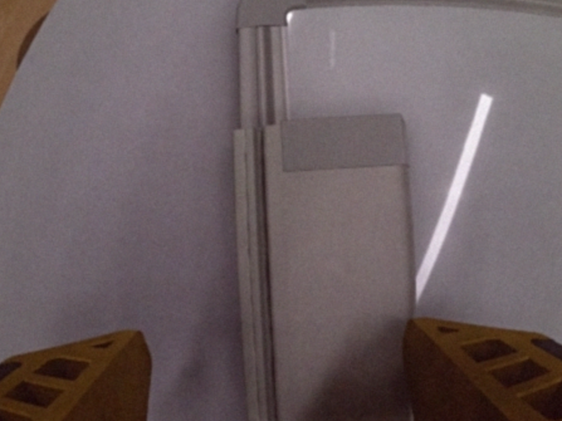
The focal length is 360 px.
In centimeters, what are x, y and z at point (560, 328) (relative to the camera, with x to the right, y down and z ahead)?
(9.7, 4.4, 9.6)

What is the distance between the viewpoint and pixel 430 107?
105 mm

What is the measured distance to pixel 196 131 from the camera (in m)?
0.124

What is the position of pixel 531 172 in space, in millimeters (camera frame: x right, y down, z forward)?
(84, -11, 101)

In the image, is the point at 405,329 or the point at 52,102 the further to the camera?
the point at 52,102

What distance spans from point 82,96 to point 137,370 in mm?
111

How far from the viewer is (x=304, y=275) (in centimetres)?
9.9

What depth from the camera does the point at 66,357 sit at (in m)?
0.067

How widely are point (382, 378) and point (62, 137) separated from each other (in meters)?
0.148

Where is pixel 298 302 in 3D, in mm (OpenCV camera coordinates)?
(5, 26, 98)

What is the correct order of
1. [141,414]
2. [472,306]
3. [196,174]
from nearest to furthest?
[141,414], [472,306], [196,174]

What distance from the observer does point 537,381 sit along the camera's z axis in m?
0.048

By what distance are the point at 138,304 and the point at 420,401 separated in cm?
9.8

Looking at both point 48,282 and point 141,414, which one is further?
point 48,282

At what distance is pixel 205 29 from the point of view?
0.126m

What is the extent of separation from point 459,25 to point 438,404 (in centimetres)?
11.8

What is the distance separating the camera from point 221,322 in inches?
4.68

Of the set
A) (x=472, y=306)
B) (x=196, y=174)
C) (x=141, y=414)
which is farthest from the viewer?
(x=196, y=174)

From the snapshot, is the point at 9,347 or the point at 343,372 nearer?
the point at 343,372

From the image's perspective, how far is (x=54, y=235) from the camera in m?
0.127

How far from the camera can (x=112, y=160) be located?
12.6cm

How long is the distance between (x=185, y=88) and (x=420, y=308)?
4.35 inches
